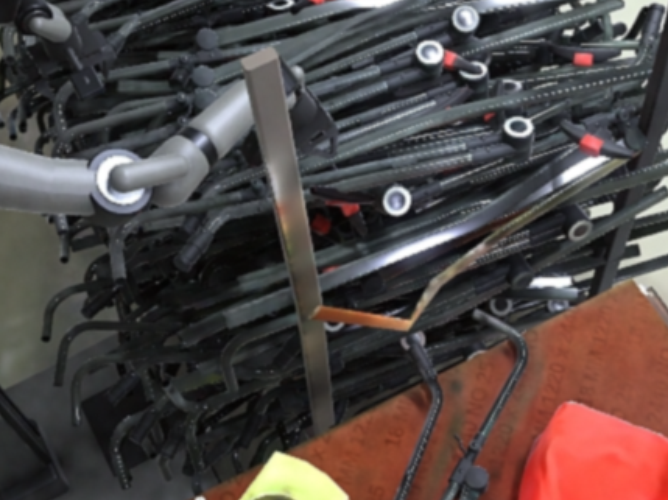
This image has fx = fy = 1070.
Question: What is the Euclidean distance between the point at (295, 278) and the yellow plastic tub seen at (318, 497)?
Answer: approx. 36 centimetres

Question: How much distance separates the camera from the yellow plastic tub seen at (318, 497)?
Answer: approx. 169 centimetres

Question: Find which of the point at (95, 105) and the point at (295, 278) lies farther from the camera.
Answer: the point at (95, 105)

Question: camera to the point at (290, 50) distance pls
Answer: approx. 184 centimetres

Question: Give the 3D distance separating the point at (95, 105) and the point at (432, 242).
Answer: approx. 79 centimetres

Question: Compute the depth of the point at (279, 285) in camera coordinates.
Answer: approx. 180 centimetres

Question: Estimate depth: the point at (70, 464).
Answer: approx. 230 centimetres

